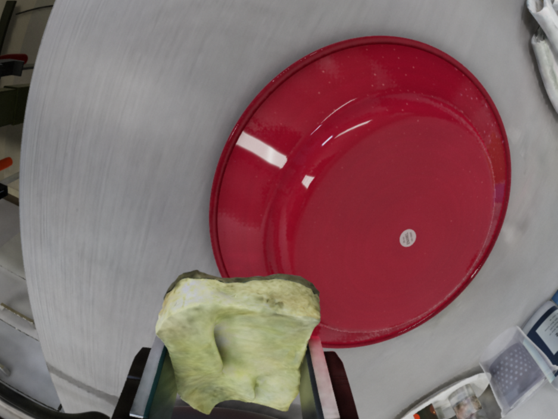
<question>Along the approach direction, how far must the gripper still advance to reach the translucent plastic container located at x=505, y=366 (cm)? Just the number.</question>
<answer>5.1</answer>
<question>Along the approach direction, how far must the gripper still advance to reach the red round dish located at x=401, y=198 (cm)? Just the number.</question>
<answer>6.7</answer>
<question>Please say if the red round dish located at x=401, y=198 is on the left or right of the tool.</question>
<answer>right</answer>
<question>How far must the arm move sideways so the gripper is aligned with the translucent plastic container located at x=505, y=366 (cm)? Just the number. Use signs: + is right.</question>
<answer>36.8</answer>
